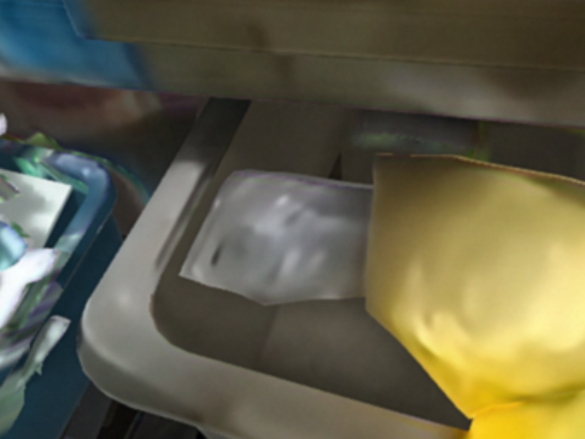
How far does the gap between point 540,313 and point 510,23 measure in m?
0.106

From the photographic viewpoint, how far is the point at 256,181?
313 millimetres

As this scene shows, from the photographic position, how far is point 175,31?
17.2cm

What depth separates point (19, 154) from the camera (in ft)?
1.076

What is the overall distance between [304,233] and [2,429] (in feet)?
0.637

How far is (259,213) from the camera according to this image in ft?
0.940

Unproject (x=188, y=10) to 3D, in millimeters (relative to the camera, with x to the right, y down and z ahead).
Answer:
(-33, -61, 165)

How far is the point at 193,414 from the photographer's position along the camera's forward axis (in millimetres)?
208

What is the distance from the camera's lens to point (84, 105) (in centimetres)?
29.9

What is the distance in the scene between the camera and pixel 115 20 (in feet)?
0.570

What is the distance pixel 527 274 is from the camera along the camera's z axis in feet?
0.665

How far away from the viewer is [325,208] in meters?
0.289

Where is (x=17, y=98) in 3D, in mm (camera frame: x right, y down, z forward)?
(-166, -67, 307)

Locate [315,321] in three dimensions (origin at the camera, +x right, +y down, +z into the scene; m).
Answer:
(0.020, 0.104, 0.472)
